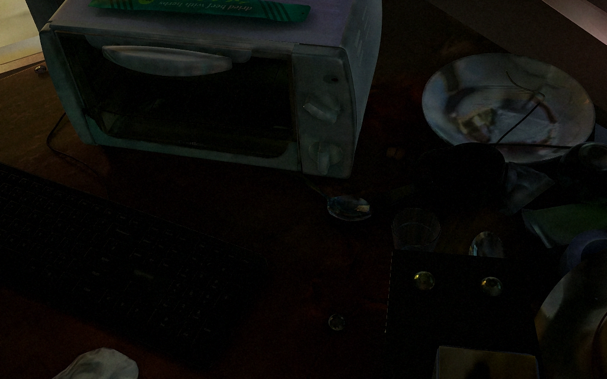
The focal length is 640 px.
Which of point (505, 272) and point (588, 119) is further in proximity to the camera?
point (588, 119)

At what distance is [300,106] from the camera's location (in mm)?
707

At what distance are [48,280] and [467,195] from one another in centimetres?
48.0

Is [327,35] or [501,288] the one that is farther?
[327,35]

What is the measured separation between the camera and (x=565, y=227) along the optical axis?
2.349 feet

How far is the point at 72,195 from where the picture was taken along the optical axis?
31.00 inches

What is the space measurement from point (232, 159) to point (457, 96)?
0.334 metres

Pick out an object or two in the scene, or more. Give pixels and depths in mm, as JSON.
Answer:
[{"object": "metal spoon", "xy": [341, 208], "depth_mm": 776}, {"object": "black keyboard", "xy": [134, 293], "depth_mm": 690}]

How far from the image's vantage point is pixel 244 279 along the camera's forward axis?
2.254ft

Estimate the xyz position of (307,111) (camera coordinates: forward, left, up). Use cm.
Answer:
(71.1, -0.4, 8.7)

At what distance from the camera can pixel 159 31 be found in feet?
2.284

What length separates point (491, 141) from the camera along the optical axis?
2.728 feet

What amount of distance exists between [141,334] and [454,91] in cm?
53.2

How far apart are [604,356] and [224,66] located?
45.6 cm

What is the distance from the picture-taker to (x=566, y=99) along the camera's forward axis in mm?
862

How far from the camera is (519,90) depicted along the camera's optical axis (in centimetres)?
89.4

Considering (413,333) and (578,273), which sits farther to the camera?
(578,273)

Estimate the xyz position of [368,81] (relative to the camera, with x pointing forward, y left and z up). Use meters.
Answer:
(0.800, -0.082, 0.136)
